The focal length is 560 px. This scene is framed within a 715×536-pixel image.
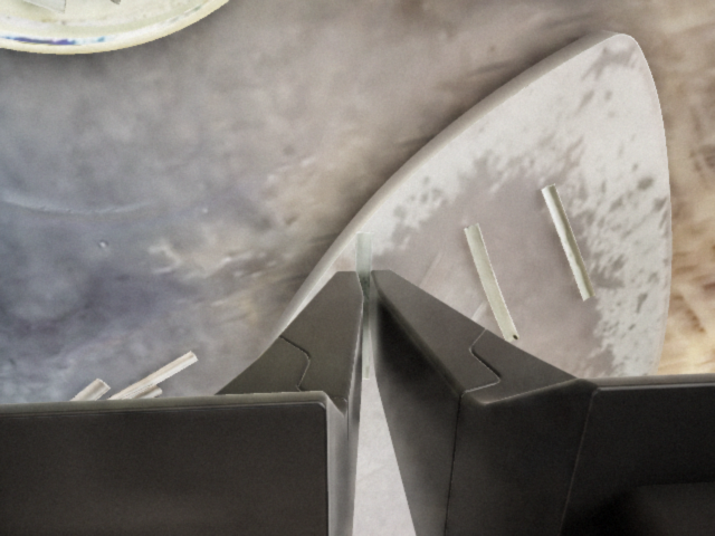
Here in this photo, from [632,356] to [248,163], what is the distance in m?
0.11

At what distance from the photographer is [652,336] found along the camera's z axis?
0.15m

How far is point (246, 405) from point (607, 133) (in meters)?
0.11

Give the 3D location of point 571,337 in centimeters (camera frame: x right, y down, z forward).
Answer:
(5.5, 1.8, 14.4)

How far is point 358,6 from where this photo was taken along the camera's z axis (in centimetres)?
11.4

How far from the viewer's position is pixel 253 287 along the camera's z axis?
141mm

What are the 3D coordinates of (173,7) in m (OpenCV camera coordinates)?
(-0.036, -0.051, 0.109)

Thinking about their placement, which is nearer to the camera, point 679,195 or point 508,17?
point 508,17

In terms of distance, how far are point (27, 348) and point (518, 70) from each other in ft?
0.45

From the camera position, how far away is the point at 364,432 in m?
0.15

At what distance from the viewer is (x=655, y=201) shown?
0.13 metres

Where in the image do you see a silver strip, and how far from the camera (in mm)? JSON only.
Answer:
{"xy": [474, 238], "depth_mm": 128}

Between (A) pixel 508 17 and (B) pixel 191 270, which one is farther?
(B) pixel 191 270

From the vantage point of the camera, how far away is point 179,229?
0.435 feet

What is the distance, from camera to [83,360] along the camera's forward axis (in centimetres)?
14.7

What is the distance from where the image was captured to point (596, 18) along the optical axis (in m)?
0.12

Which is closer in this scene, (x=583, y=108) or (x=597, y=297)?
(x=583, y=108)

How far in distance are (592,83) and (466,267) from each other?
0.155ft
